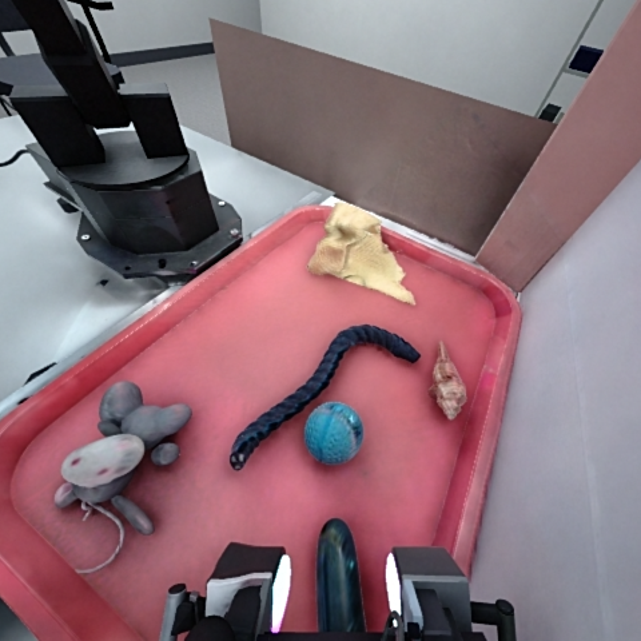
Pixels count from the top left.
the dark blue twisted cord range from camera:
19.2 centimeters.
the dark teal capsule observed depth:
15.5 centimeters.
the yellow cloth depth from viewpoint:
32.8 centimeters.
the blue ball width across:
3.9 centimeters.
